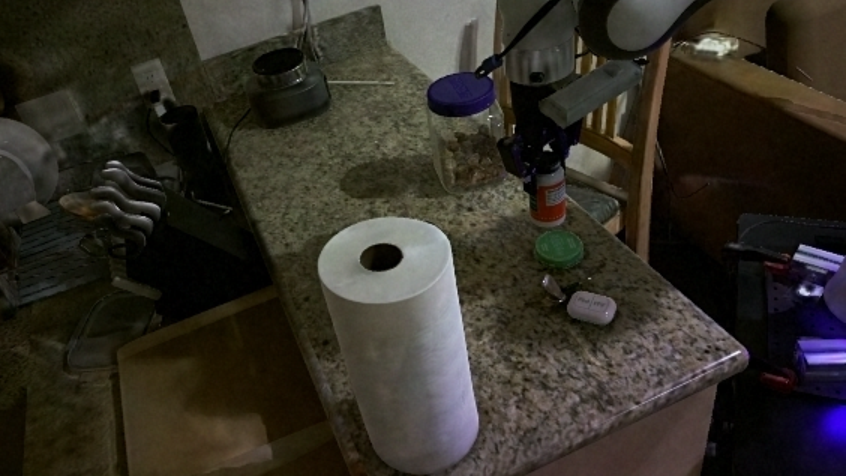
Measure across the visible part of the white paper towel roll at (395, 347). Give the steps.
Actual span ~ 13.0 cm
Endpoints: (345, 362), (463, 327)
Apparent span = sqrt((463 - 345)**2 + (362 - 327)**2) = 123 px
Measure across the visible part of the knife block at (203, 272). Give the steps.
Actual span ~ 20.9 cm
Endpoints: (145, 241), (245, 295)
Apparent span = sqrt((245 - 145)**2 + (295 - 241)**2) = 114 px
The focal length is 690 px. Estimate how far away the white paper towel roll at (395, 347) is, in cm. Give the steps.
Depth = focal length * actual span / apparent span = 690 * 13.0 / 123 = 72.9 cm
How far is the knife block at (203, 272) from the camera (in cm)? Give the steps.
Depth = focal length * actual span / apparent span = 690 * 20.9 / 114 = 126.5 cm
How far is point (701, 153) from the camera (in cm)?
200.8
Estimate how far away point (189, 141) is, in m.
1.442
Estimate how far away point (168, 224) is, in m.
1.122
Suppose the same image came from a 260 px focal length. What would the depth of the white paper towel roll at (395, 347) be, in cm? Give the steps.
Depth = focal length * actual span / apparent span = 260 * 13.0 / 123 = 27.5 cm
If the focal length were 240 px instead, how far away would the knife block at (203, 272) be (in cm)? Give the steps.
Depth = focal length * actual span / apparent span = 240 * 20.9 / 114 = 44.0 cm
